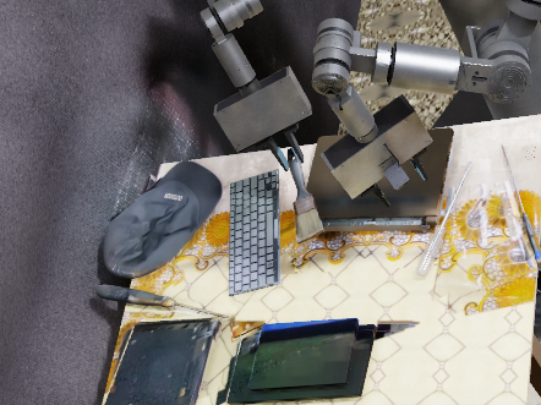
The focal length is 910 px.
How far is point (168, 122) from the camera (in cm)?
207.1
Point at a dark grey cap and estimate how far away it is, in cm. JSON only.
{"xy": [165, 211], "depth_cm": 187.3}
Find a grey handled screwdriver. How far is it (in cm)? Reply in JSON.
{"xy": [149, 300], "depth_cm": 180.8}
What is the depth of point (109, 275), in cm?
198.3
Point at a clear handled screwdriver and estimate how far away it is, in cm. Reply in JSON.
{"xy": [430, 258], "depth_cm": 155.5}
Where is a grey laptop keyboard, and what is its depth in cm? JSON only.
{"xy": [258, 231], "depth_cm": 176.8}
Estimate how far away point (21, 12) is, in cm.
172.4
